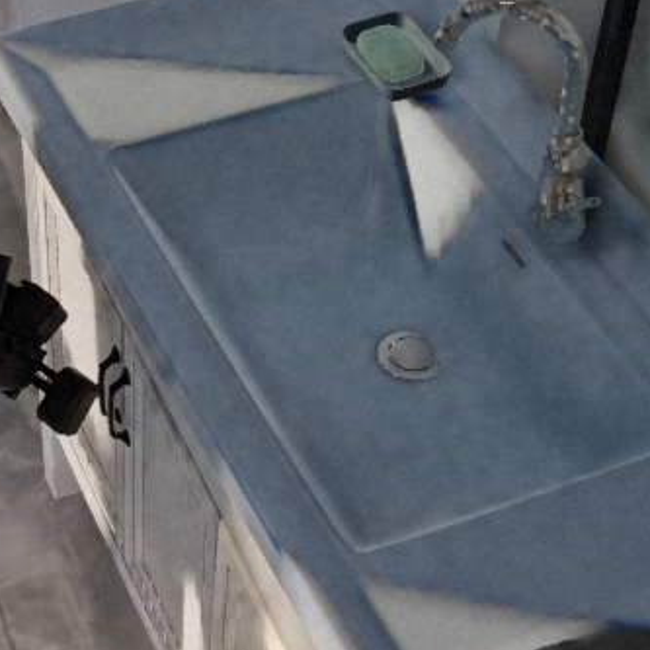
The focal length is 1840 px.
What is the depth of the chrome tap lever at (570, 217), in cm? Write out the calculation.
Physical size: about 4.6 cm
Edges: (570, 195), (570, 242)
Apparent size = 242 - 195 = 47 px
Depth = focal length * physical size / apparent size = 1840 * 4.6 / 47 = 180.1 cm
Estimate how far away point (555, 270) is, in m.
1.853
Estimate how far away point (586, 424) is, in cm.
180.9
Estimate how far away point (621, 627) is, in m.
1.543
